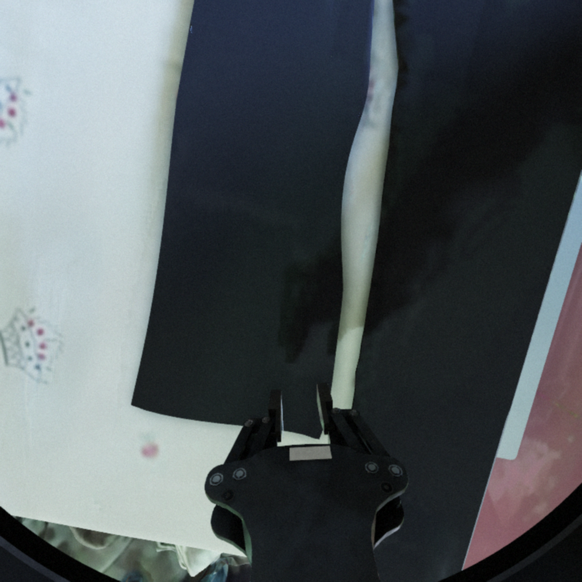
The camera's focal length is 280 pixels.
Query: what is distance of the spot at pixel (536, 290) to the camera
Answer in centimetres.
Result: The z-distance from the camera to the spot at pixel (536, 290) is 22.2 centimetres.
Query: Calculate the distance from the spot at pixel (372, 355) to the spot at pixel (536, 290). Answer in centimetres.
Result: The distance of the spot at pixel (372, 355) from the spot at pixel (536, 290) is about 13.8 centimetres.
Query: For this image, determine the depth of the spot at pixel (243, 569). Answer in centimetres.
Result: Measured from the camera, the spot at pixel (243, 569) is 44.6 centimetres away.
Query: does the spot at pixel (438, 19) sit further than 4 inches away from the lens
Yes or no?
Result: Yes.
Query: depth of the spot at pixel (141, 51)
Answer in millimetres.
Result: The spot at pixel (141, 51) appears at a camera distance of 208 millimetres.
